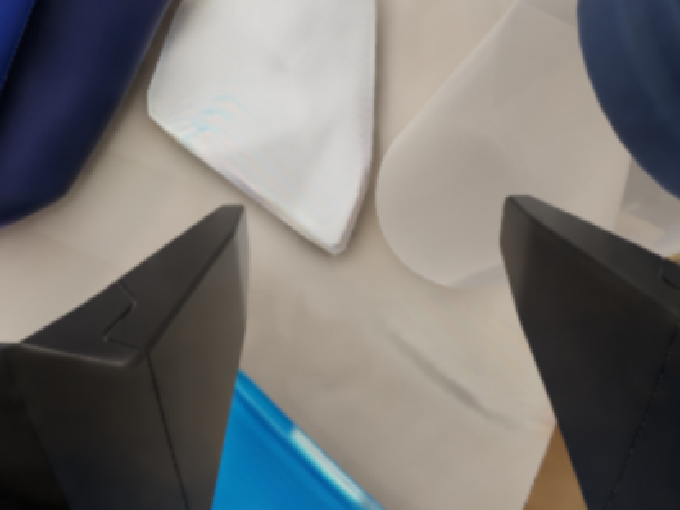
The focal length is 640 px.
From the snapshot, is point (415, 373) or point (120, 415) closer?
point (120, 415)

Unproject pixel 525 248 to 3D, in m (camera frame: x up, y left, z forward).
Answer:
(0.001, -0.029, 0.099)

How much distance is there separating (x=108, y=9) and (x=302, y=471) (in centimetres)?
21.0

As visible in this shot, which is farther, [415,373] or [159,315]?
[415,373]

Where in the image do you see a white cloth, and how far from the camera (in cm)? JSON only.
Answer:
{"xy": [244, 35], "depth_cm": 27.3}

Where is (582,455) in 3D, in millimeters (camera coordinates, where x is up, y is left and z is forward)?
(-29, -34, 84)

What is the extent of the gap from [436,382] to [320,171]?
112 mm

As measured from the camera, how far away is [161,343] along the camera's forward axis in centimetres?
6.4

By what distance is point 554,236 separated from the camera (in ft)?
0.289

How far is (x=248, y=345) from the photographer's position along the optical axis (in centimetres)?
28.6

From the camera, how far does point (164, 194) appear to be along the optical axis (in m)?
0.286

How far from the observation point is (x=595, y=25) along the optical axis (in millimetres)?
112

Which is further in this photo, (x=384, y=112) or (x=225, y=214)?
(x=384, y=112)

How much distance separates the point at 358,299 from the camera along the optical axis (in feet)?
0.969

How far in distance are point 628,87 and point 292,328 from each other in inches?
8.14

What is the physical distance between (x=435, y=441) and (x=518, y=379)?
0.051 m

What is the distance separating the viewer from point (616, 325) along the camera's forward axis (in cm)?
7.4

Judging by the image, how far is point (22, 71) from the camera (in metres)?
0.247
